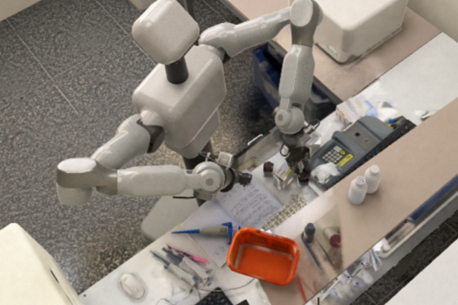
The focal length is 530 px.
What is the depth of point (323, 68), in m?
2.346
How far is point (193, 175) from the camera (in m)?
1.463
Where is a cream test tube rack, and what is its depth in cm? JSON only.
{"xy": [277, 222], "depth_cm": 196.9}
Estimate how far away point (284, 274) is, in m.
1.455
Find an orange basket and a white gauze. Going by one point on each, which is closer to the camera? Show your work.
Orange basket: at (245, 257), depth ≈ 148.1 cm
White gauze: at (330, 169), depth ≈ 194.9 cm
Depths: 148.1 < 194.9
Answer: orange basket
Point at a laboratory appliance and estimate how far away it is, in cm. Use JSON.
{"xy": [345, 32], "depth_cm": 216.9}
